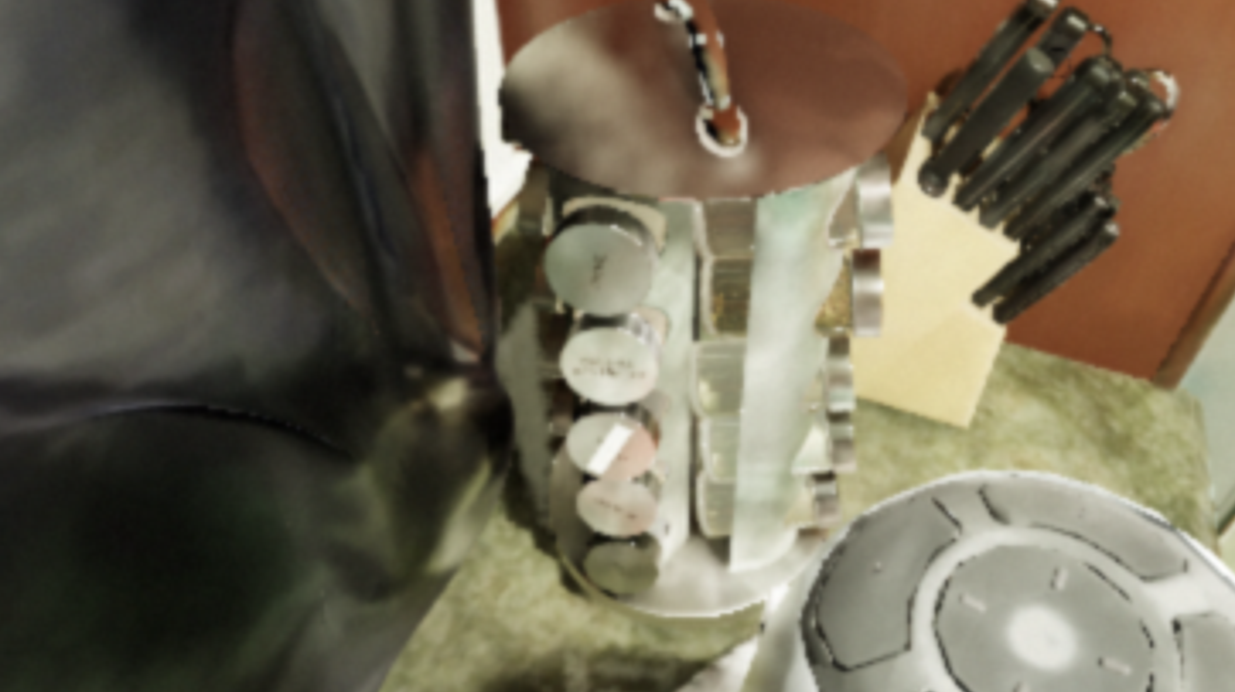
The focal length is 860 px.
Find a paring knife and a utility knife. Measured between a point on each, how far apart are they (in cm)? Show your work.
Paring knife: pixel (1014, 226), depth ≈ 53.5 cm
Utility knife: pixel (1052, 158), depth ≈ 49.2 cm
Difference across the image ≈ 3.7 cm
Depth difference = 53.5 - 49.2 = 4.3 cm
Total distance = √(difference across the image² + depth difference²) = √(3.7² + 4.3²) = 5.7 cm
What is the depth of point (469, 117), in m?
0.413
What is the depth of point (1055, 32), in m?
0.480
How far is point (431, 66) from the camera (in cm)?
39.6
